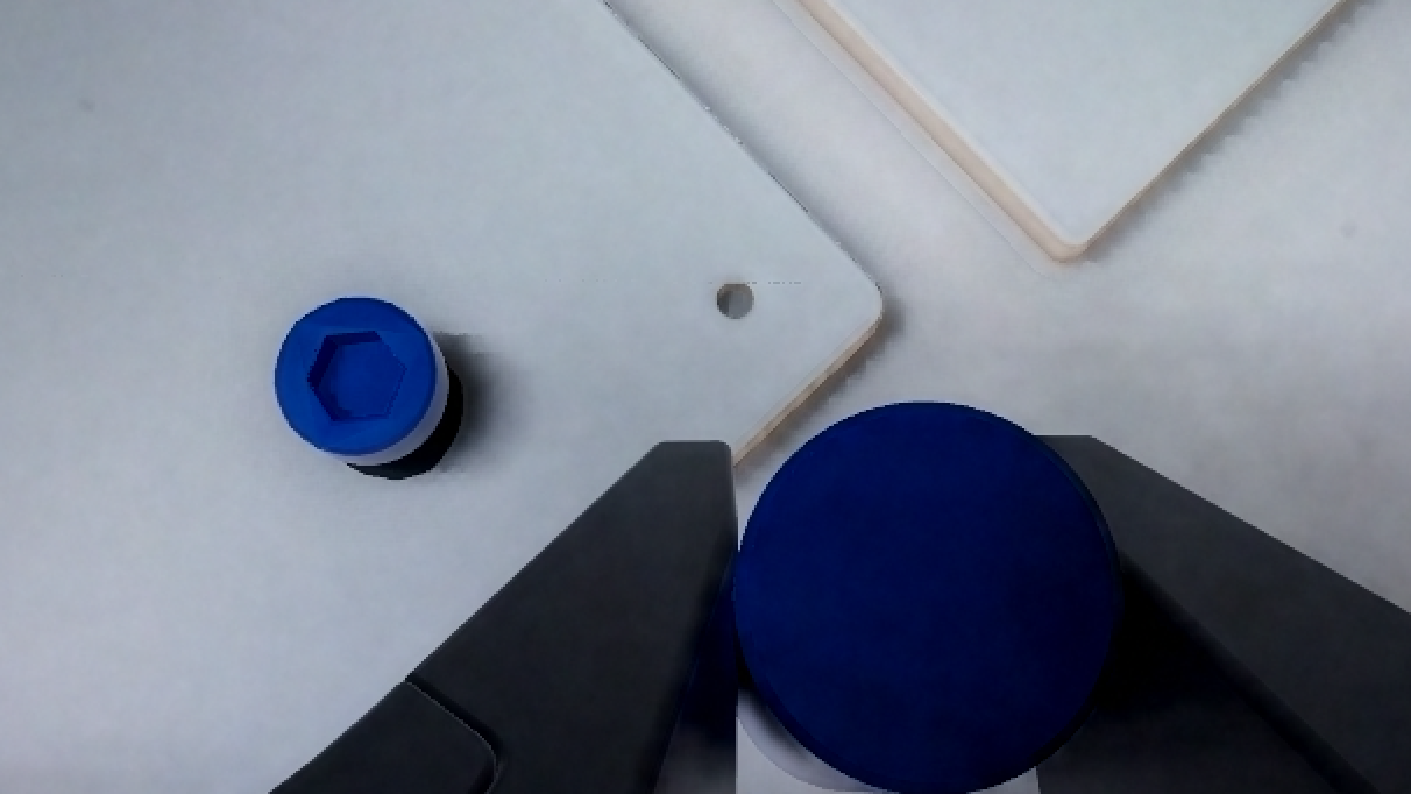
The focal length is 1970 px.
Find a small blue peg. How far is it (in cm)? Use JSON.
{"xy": [362, 369], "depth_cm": 16.0}
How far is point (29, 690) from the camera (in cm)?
16.8
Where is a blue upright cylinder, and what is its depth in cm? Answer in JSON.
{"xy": [969, 539], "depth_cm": 8.1}
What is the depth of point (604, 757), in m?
0.067
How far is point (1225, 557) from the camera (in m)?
0.087
